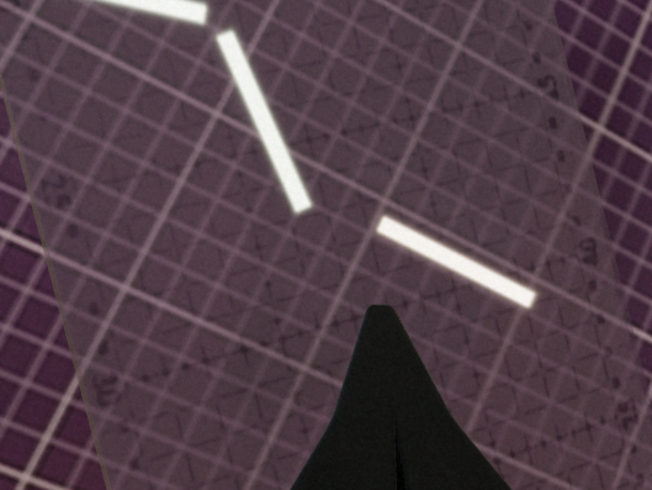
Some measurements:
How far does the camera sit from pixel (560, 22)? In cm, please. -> 14.6 centimetres
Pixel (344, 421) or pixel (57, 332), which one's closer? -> pixel (344, 421)
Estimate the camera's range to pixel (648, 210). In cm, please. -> 14.8 centimetres
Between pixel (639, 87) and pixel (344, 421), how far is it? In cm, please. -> 14.6 centimetres
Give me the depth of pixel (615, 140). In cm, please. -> 14.7 centimetres
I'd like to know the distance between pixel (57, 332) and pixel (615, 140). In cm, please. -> 16.4 centimetres
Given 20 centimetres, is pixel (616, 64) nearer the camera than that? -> yes
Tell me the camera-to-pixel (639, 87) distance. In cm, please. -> 14.9 centimetres
